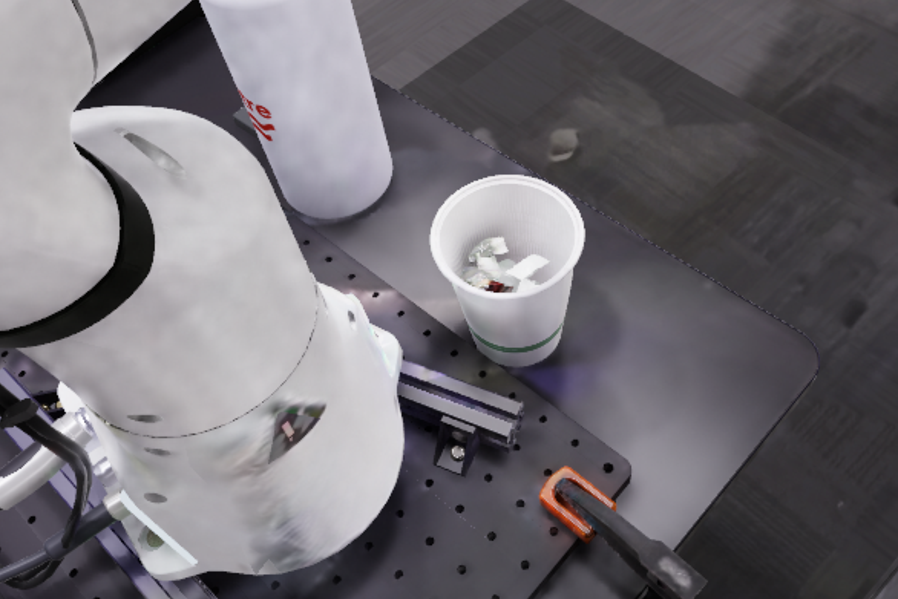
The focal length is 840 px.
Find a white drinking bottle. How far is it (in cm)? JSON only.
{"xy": [256, 26], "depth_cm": 49.8}
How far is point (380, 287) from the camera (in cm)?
59.6
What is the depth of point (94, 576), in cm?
50.0
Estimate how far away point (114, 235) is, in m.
0.238
